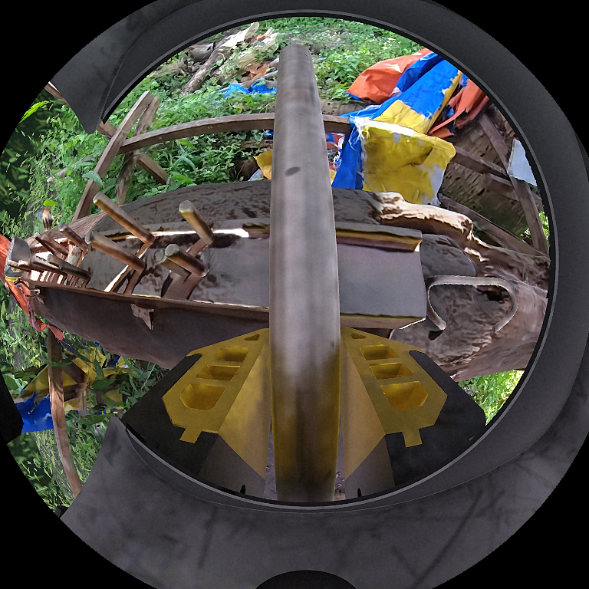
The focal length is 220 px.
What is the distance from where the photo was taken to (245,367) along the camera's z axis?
0.062 m

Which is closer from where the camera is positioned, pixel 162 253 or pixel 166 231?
pixel 162 253

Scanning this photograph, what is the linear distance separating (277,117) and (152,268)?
127mm

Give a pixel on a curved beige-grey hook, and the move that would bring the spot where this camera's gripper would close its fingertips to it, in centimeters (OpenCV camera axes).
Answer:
(462, 281), offset (15.1, -3.2, 6.8)

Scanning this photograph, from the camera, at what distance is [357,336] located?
0.083 meters

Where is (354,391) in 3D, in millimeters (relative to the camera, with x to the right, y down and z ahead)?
(18, 29, 61)

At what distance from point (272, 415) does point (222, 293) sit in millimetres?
80

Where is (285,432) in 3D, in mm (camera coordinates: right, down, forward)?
(-3, 50, 70)

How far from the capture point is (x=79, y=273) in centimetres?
13.3

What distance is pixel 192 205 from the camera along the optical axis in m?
0.108

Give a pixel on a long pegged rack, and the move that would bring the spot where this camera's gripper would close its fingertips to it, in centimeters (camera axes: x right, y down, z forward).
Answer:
(175, 261), offset (-6.8, -3.7, 0.8)

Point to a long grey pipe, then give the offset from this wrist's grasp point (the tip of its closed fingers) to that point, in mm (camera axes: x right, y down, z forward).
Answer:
(296, 389), offset (-4, 12, -28)

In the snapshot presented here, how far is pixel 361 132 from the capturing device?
0.464 metres

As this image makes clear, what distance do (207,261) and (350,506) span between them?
0.144m

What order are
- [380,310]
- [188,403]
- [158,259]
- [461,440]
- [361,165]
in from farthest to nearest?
[361,165] > [380,310] > [158,259] > [188,403] > [461,440]

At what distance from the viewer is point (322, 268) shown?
0.250 feet

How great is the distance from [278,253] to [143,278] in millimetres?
120

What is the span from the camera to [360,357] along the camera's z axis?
0.065 metres

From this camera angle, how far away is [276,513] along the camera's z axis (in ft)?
0.035

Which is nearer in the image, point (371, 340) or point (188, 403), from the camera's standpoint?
point (188, 403)
